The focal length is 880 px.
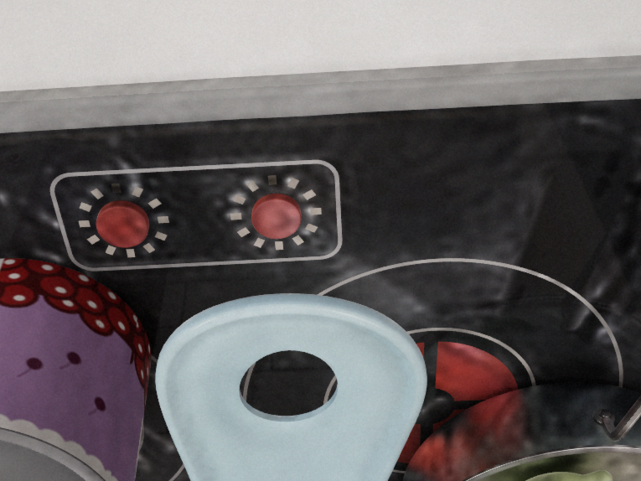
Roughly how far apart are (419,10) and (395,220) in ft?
0.17

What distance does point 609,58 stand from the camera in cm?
19.3

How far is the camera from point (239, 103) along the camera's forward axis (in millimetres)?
192

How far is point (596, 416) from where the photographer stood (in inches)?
9.10

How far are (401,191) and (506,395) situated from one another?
73mm

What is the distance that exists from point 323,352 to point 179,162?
0.12 meters

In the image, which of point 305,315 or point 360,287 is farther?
point 360,287

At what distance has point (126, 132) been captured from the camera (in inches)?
7.71

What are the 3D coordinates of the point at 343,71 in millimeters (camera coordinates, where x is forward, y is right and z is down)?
(193, 5, -37)

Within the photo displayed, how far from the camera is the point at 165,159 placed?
200 millimetres

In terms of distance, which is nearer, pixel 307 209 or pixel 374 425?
pixel 374 425

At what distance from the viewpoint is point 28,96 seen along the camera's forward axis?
0.19 m

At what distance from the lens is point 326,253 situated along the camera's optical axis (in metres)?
0.22

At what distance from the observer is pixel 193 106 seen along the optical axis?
19.2cm

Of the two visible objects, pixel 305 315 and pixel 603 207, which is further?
pixel 603 207

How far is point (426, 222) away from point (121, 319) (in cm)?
8.0

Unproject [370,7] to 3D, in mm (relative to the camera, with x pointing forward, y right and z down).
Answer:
(185, 10, -48)

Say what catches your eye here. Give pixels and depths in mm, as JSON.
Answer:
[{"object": "cylindrical container", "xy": [62, 364], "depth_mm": 193}]
